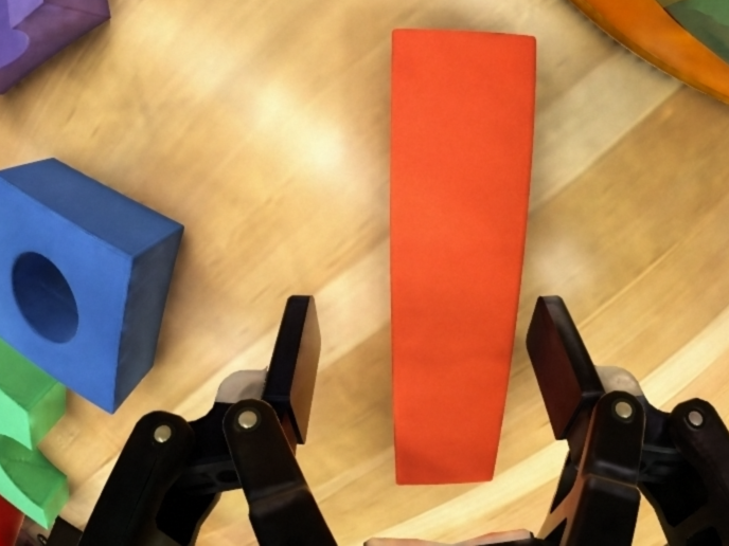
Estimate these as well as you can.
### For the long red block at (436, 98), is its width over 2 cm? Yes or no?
yes

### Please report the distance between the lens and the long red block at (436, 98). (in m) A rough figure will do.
0.10 m

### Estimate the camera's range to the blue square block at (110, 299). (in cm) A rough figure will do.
12 cm

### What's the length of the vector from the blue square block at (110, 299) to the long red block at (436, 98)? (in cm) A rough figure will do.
12 cm

